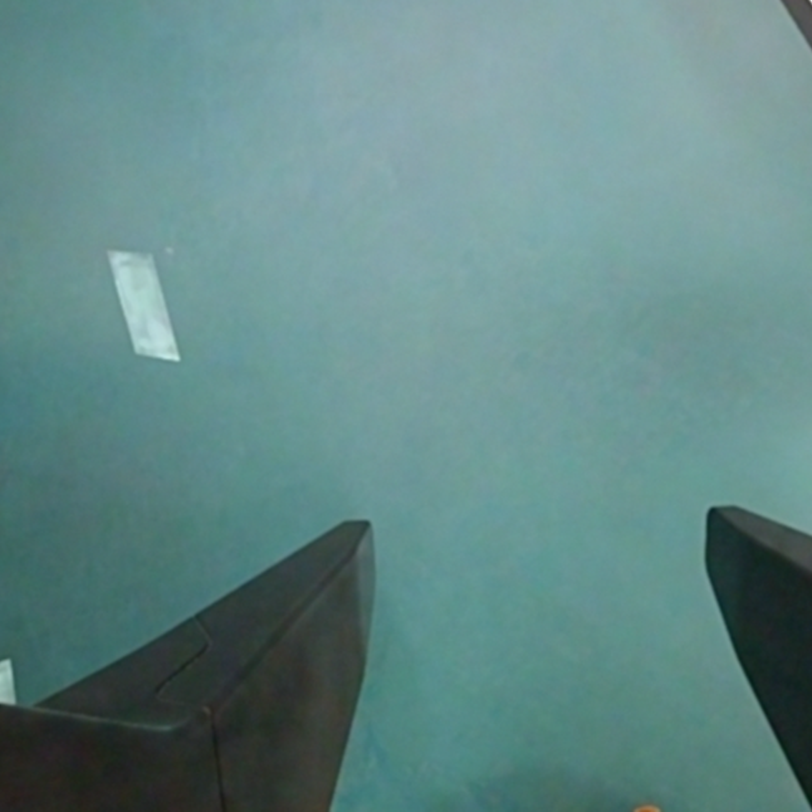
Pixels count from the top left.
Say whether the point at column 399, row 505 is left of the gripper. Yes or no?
Yes
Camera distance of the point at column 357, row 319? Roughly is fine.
23 cm
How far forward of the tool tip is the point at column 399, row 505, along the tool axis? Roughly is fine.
10 cm
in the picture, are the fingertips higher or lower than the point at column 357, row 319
Lower
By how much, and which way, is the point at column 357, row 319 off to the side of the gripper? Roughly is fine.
5 cm to the left
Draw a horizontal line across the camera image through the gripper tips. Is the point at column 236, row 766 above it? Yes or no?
No
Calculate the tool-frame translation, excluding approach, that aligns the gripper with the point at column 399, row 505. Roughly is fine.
3 cm to the left; 4 cm down
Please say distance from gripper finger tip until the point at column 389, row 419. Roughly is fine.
12 cm
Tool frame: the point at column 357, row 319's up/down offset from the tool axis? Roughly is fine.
1 cm up
